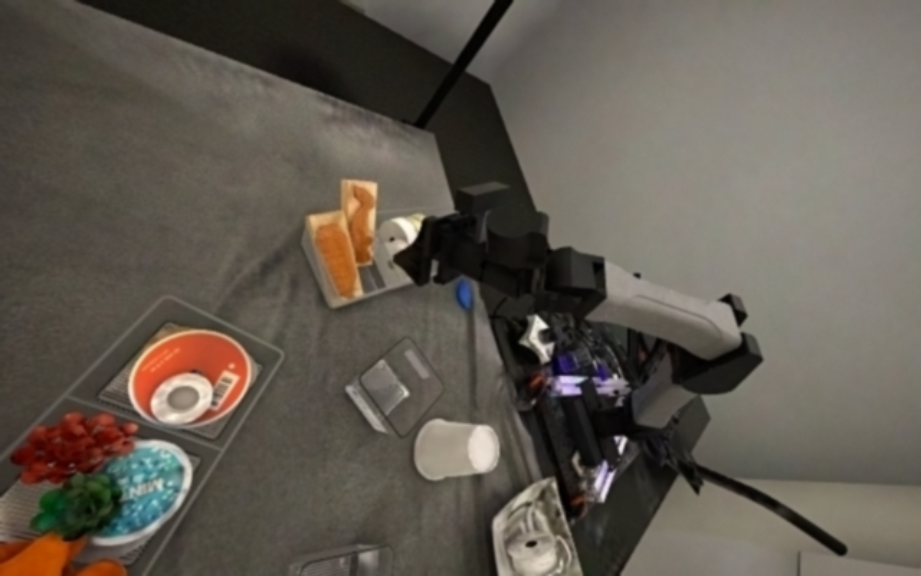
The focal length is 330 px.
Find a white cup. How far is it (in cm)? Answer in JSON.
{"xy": [435, 447], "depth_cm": 48.6}
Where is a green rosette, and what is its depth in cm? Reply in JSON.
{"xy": [78, 504], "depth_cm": 26.3}
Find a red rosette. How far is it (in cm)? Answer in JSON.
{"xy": [78, 450], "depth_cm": 26.8}
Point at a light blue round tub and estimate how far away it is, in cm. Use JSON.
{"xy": [166, 471], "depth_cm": 30.7}
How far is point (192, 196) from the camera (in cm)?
44.0
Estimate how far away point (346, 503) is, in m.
0.431
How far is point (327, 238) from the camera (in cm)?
47.3
